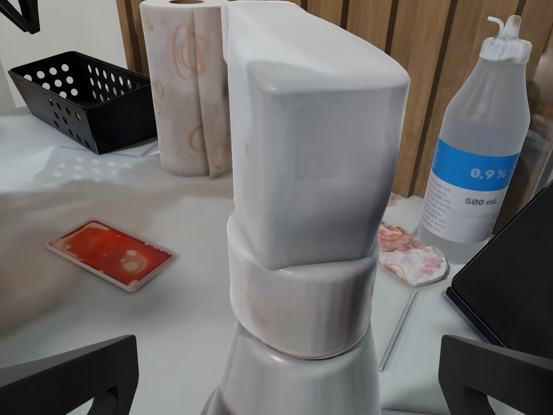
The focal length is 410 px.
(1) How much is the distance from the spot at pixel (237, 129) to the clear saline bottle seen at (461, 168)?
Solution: roughly 33.5 centimetres
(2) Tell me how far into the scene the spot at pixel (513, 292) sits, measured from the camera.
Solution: roughly 32.2 centimetres
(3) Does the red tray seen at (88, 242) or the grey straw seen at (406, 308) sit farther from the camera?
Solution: the red tray
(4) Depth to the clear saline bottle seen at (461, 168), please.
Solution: roughly 35.7 centimetres
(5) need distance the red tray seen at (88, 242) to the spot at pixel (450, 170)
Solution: roughly 36.0 centimetres
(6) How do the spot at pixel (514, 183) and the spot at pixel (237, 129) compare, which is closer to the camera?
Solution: the spot at pixel (237, 129)
